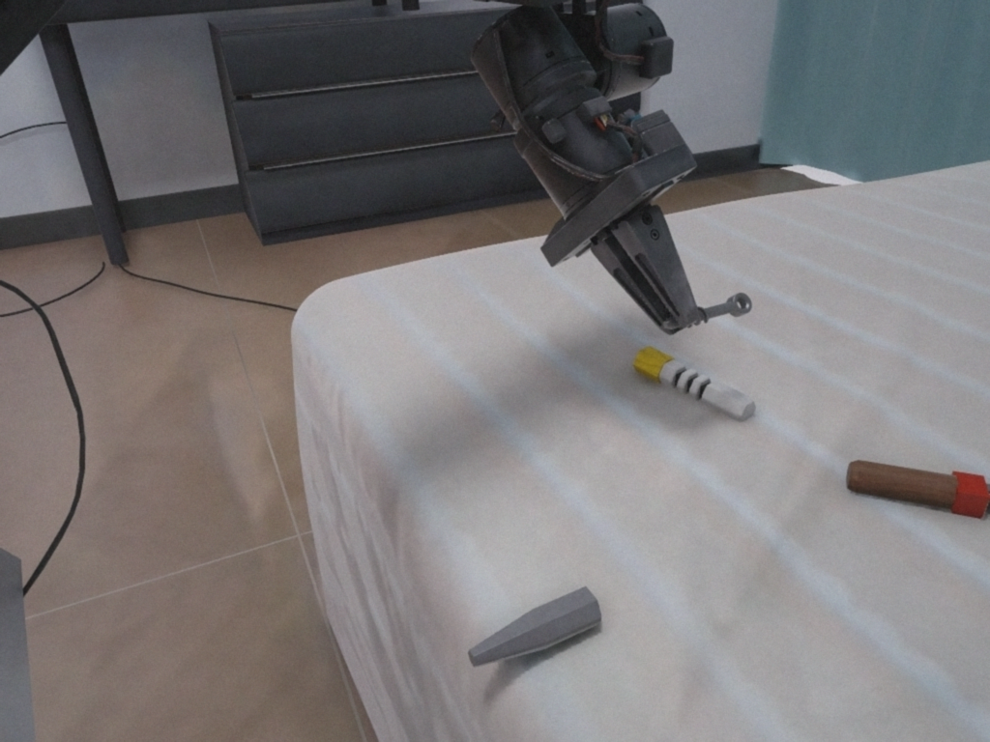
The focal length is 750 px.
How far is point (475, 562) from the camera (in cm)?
41.1
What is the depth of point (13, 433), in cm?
132.2
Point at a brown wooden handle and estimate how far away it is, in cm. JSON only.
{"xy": [931, 485], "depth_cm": 42.4}
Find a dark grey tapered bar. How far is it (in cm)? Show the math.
Location: (548, 623)
Endpoints: (469, 660), (598, 601)
Apparent span = sqrt((598 - 469)^2 + (660 - 601)^2) = 142 px
True span ≈ 6.6 cm
Distance = focal length * true span / apparent span = 750 * 6.6 / 142 = 34.9 cm
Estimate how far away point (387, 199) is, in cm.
216.5
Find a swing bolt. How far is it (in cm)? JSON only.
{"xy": [717, 311], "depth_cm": 46.8}
